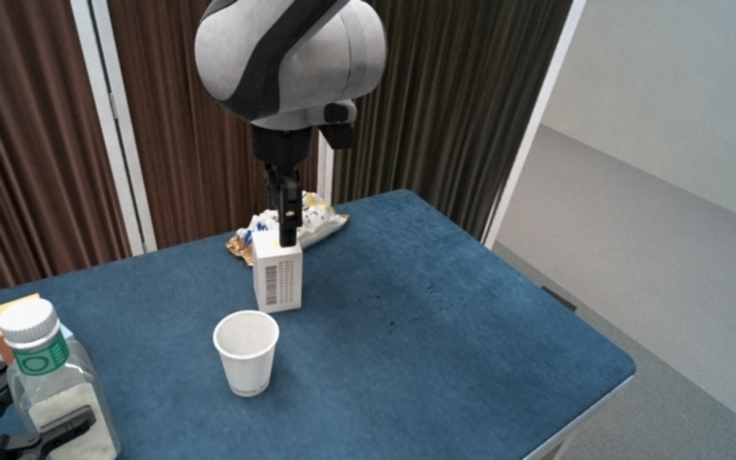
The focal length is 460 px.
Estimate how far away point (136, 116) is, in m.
0.85
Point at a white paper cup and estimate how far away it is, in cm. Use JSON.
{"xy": [239, 348], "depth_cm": 59.2}
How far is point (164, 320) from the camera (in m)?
0.66
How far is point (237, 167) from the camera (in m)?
1.10
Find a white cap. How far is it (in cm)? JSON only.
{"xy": [42, 313], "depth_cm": 36.0}
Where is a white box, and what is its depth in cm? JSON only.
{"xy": [279, 268], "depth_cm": 64.7}
